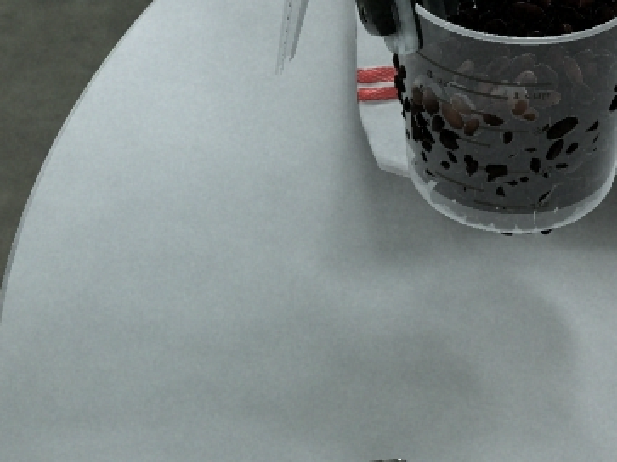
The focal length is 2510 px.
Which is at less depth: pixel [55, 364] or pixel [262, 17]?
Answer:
Measured from the camera, the closer of pixel [55, 364] and pixel [262, 17] is pixel [55, 364].
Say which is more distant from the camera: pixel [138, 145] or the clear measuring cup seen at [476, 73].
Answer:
Between pixel [138, 145] and the clear measuring cup seen at [476, 73], the greater distance from the camera belongs to pixel [138, 145].
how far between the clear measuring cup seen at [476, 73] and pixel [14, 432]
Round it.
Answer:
In the real scene, the clear measuring cup seen at [476, 73] and pixel [14, 432] are separated by 20 centimeters, point to point.
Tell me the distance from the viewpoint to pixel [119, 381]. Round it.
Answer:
In camera coordinates, pixel [119, 381] has a depth of 85 centimeters.
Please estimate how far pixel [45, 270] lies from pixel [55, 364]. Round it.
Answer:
The straight-line distance between pixel [45, 270] and pixel [55, 364] is 5 centimeters.
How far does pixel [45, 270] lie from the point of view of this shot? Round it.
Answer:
The picture puts pixel [45, 270] at a depth of 90 centimeters.
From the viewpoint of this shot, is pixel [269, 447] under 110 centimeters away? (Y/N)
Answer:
Y
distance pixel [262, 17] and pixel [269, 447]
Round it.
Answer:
From pixel [262, 17] to pixel [269, 447] it is 25 centimeters.
